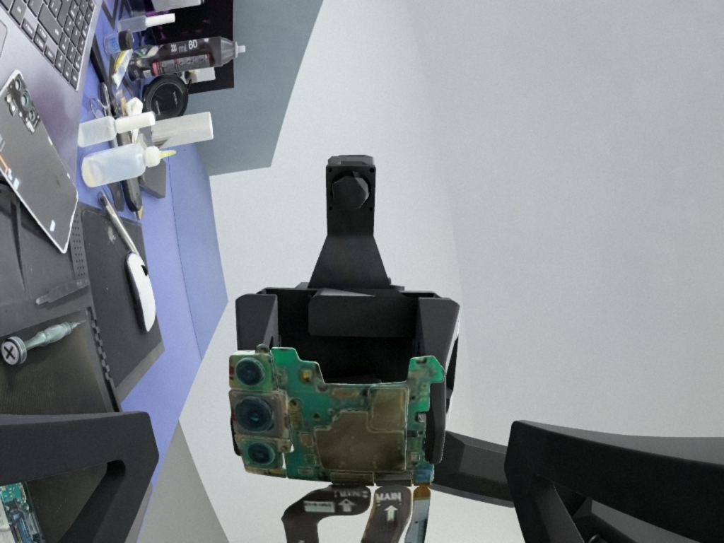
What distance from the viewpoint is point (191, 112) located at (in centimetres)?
107.1

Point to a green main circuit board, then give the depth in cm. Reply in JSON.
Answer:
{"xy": [328, 449], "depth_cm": 10.3}

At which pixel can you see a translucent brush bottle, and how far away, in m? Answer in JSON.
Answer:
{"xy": [98, 129], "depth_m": 0.281}

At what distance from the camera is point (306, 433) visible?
104mm

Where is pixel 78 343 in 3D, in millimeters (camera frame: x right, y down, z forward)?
(-238, 60, 240)

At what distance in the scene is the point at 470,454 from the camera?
1.505 ft

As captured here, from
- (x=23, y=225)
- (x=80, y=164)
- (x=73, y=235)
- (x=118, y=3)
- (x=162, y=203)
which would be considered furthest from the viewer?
(x=162, y=203)

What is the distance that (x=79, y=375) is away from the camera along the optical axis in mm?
229

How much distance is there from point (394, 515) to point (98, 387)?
290 mm

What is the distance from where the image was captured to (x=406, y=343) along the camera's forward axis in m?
0.20

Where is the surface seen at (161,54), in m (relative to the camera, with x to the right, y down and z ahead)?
(-0.322, -0.349, 0.457)

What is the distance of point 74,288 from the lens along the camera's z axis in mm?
238

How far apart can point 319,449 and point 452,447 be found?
0.44 m

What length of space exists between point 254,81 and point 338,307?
1034 mm

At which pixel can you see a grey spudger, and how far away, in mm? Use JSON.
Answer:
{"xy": [77, 285], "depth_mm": 245}

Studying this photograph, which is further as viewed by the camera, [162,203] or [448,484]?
[162,203]

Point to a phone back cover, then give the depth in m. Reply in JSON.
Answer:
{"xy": [19, 158], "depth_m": 0.160}

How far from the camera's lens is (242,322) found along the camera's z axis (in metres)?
0.15

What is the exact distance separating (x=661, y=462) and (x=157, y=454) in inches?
4.02

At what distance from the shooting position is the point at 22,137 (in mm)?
161

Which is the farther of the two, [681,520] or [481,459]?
[481,459]
